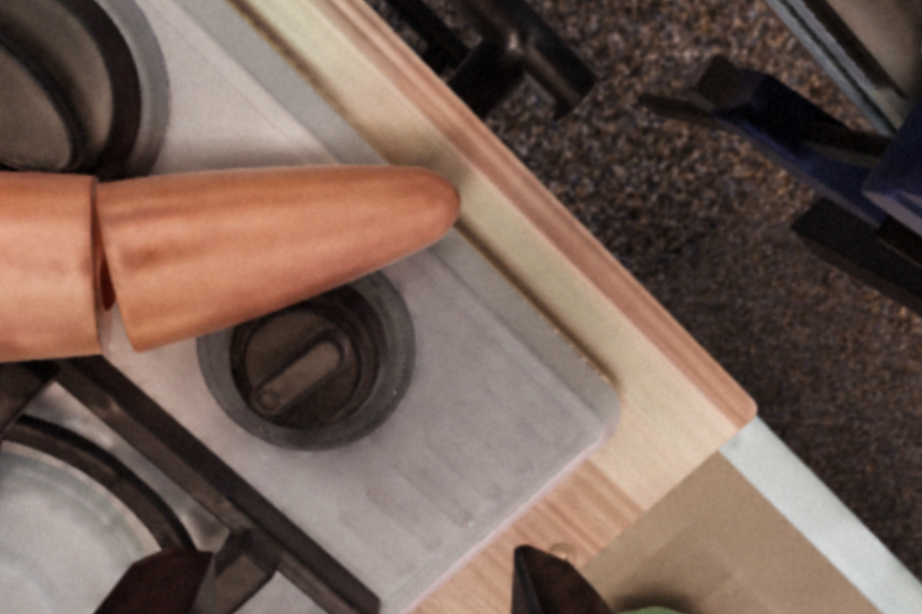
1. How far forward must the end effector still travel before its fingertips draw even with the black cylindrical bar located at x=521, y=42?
10.5 centimeters
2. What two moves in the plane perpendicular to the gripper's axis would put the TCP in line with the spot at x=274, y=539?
Left: 1.9 centimeters, down: 1.1 centimeters
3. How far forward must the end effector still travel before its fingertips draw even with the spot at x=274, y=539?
4.9 centimeters
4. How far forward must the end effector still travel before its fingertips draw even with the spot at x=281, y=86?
5.9 centimeters
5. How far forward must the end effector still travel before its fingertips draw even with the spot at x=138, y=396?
5.6 centimeters
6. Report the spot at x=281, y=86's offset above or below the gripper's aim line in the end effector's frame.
Up: 8.8 centimeters
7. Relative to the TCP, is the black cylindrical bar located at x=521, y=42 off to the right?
Yes
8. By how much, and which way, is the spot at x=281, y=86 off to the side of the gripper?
Left: 1.6 centimeters
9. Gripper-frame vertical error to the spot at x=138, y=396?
Up: 2.2 centimeters
